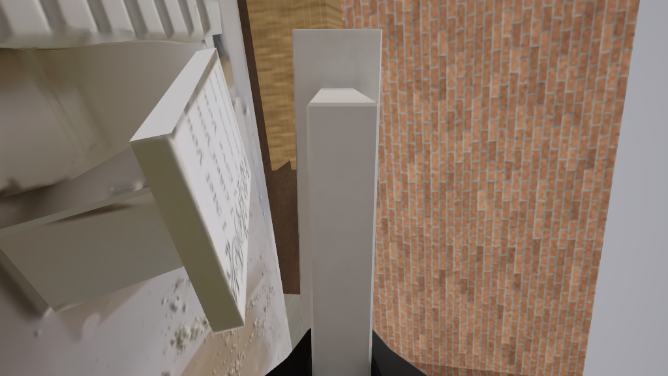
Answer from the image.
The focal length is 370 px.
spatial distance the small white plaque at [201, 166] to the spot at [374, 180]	0.119 metres
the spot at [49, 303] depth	0.190 metres
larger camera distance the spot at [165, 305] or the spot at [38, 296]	the spot at [165, 305]
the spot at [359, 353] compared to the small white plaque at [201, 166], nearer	the spot at [359, 353]
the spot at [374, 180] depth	0.096 metres
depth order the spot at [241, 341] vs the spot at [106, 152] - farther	the spot at [241, 341]
